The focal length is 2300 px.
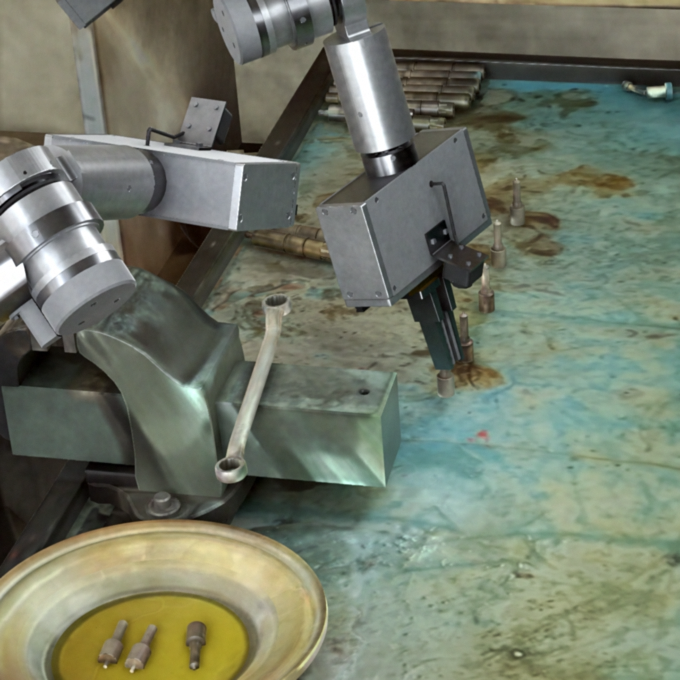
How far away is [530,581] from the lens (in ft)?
5.352

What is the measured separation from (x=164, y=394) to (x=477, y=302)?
1.338ft

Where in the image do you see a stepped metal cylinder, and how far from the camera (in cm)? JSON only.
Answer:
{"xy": [496, 261], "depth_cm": 202.2}

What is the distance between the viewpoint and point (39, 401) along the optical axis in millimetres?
1710

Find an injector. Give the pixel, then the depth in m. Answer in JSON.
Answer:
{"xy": [272, 238], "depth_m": 2.074}

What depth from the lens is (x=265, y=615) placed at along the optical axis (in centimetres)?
158.6

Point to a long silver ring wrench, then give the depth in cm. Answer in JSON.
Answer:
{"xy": [270, 338], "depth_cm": 172.4}

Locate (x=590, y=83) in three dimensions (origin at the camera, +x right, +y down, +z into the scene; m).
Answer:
(0.256, -0.263, 2.350)

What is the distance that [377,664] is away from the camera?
5.127 feet

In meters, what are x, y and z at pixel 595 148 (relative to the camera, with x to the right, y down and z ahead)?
(0.247, -0.185, 2.220)

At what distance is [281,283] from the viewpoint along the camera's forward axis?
2031mm

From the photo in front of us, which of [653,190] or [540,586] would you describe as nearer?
[540,586]

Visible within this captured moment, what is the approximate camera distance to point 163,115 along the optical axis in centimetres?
267.7

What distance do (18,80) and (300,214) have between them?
988 mm

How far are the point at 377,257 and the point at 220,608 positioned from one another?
287mm

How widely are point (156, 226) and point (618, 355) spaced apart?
91.9 cm

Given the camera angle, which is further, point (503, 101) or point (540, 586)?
point (503, 101)

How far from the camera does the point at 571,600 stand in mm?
1609

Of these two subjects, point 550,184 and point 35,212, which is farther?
point 550,184

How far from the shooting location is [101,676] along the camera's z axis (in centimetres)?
155.8
